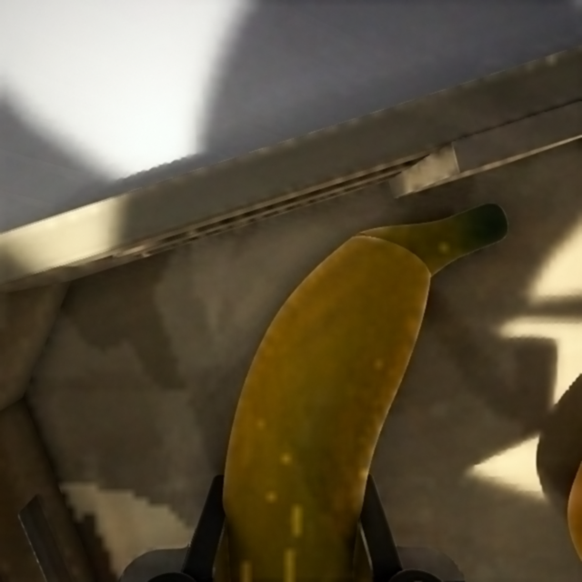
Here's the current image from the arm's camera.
**Determine the additional camera distance of the surface at (104, 408) over the yellow banana at pixel (336, 420).
(A) 22mm (B) 43mm (C) 11mm**
(B)

**Of the surface at (38, 25) and the surface at (255, 192), which sits deeper in the scene?
(A) the surface at (38, 25) (B) the surface at (255, 192)**
(A)

**Looking at this photo, would you say the surface at (24, 200) is nearer to the camera than the surface at (260, 384)?
(A) No (B) Yes**
(A)

**Quick one: depth of the surface at (198, 156)?
(A) 76mm (B) 331mm (C) 203mm (D) 124mm**
(D)

**Quick one: depth of the surface at (35, 42)?
(A) 255mm (B) 120mm (C) 541mm (D) 57mm**
(B)

**I'd like to know the distance between the yellow banana at pixel (336, 420) and the surface at (104, 408).
(A) 28mm (B) 80mm (C) 47mm**
(B)

